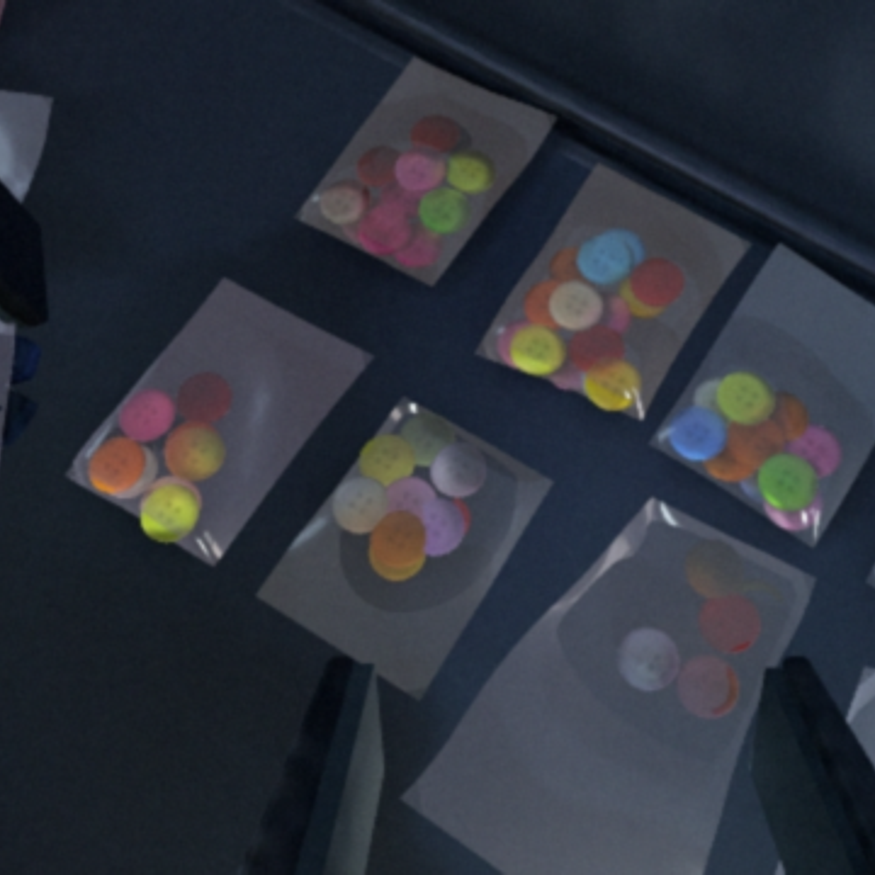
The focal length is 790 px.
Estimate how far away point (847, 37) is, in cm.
17.8
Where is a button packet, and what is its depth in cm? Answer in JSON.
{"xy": [764, 421], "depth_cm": 20.6}
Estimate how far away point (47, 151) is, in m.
0.250
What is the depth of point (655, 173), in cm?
24.8
